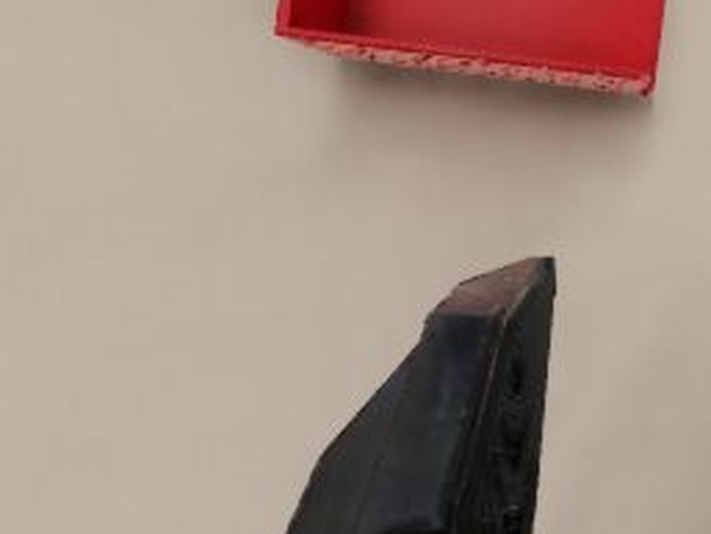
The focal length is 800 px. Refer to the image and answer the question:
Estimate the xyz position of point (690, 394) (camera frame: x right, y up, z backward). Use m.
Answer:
(0.078, -0.031, -0.179)

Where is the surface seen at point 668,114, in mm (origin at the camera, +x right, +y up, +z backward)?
(71, 35, -172)

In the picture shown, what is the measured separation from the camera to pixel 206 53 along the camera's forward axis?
0.205 meters

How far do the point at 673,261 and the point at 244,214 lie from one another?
0.102m

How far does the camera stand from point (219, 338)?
0.699 ft

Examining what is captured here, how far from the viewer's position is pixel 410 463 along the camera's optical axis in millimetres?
64

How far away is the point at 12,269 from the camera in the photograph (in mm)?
227

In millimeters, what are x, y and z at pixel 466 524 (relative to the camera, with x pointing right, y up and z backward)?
(9, -19, -61)

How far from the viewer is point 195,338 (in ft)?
0.705

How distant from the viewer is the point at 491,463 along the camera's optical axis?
67 millimetres

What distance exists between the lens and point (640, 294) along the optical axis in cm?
17.9

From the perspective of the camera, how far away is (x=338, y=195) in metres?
0.199

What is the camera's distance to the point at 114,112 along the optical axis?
0.701 feet
